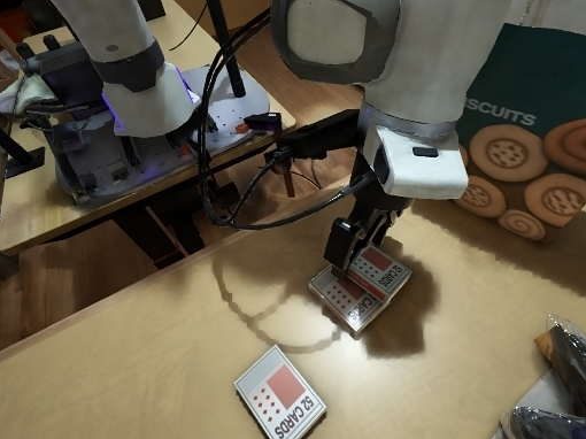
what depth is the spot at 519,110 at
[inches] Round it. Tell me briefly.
About 13 inches.
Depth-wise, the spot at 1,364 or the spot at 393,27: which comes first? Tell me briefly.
That's the spot at 393,27.
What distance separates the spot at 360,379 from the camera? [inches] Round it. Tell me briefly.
It's about 14 inches away.
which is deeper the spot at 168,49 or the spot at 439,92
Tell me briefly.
The spot at 168,49 is farther.
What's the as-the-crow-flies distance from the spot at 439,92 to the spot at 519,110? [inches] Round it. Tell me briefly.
Estimated: 7 inches.
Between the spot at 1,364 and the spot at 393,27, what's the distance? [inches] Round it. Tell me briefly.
25 inches
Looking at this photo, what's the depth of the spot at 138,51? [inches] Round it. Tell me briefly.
Estimated at 20 inches.
